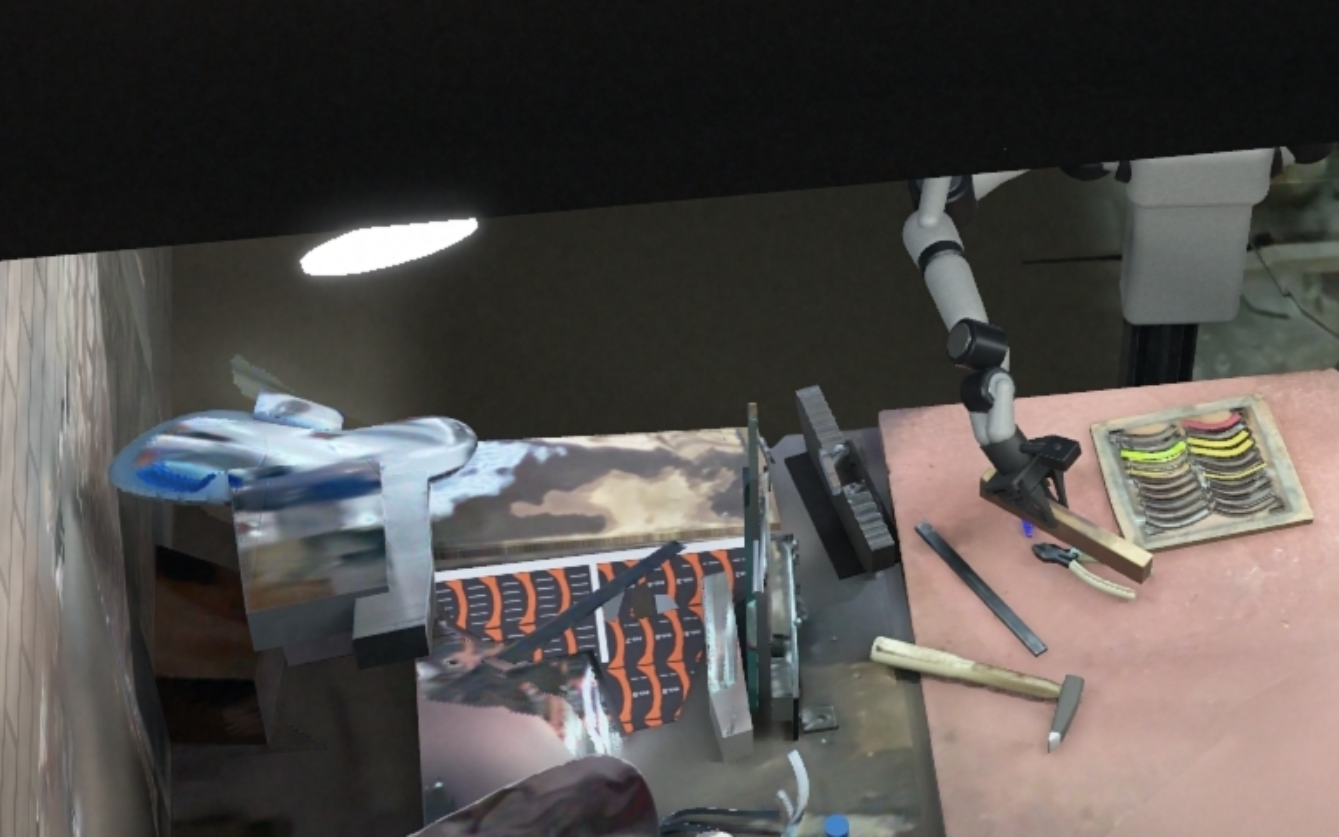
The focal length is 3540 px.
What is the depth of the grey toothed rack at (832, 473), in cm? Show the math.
Actual size: about 10.2 cm
Edges: (802, 498), (866, 468)
Size in pixels = sqrt((866 - 802)^2 + (498 - 468)^2) = 71 px
Depth = focal length * actual size / size in pixels = 3540 * 10.2 / 71 = 508.6 cm
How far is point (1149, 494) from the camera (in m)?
4.781
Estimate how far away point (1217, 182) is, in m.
4.921
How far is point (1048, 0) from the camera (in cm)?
284.7
